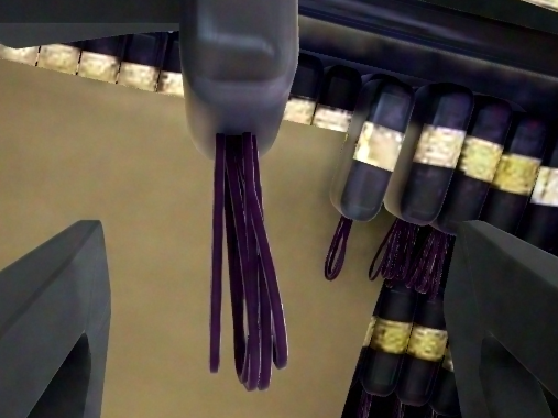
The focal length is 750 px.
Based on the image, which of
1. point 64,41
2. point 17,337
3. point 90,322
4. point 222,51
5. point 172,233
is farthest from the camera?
point 172,233

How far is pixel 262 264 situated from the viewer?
150mm

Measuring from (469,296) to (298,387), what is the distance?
17.69 inches

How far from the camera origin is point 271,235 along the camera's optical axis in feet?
1.658

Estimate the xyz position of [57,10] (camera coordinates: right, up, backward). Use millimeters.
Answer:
(-64, 57, -211)

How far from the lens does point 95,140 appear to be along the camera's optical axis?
48.6cm

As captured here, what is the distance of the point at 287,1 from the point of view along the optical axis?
0.502 ft

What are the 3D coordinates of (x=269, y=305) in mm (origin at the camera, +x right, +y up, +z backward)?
(-2, -19, -149)

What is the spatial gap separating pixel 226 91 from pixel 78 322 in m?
0.082

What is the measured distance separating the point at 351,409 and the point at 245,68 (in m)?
0.494

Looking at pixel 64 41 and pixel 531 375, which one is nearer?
pixel 531 375

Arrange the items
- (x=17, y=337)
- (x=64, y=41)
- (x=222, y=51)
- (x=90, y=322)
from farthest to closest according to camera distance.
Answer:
(x=64, y=41)
(x=222, y=51)
(x=90, y=322)
(x=17, y=337)

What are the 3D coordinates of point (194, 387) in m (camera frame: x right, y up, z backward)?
(-0.059, -0.125, -0.518)

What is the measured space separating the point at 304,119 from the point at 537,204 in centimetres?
15.5

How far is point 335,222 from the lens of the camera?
0.507 m

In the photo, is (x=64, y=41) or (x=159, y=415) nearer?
(x=64, y=41)

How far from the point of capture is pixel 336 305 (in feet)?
1.695

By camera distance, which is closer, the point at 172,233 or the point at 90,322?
the point at 90,322

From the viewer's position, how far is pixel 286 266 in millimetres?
509

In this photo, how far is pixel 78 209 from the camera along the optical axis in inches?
19.36

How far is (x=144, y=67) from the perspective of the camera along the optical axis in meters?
0.484

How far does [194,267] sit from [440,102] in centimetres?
19.3

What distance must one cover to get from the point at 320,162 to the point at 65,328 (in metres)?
0.433
